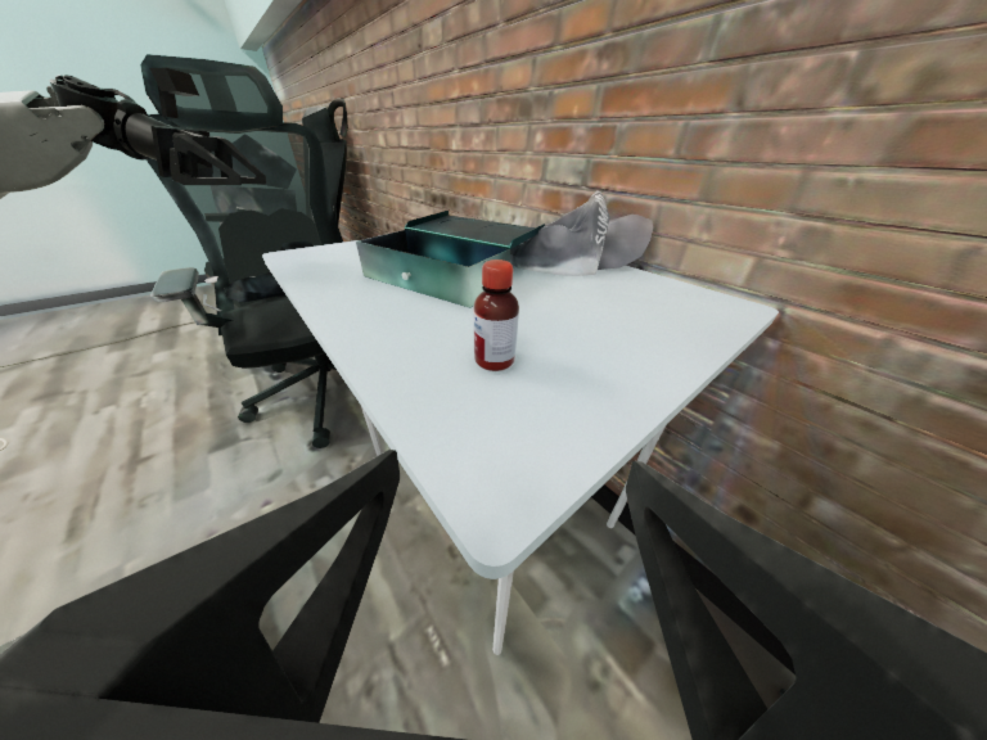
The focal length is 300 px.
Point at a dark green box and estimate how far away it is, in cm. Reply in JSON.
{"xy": [446, 246], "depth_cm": 57.1}
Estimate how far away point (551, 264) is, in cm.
58.6
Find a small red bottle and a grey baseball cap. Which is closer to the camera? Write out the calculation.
Small red bottle: pixel (492, 344), depth ≈ 30.8 cm
Grey baseball cap: pixel (590, 230), depth ≈ 54.5 cm
Depths: 30.8 < 54.5
Closer: small red bottle
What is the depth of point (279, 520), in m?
0.06
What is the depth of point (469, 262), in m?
0.56
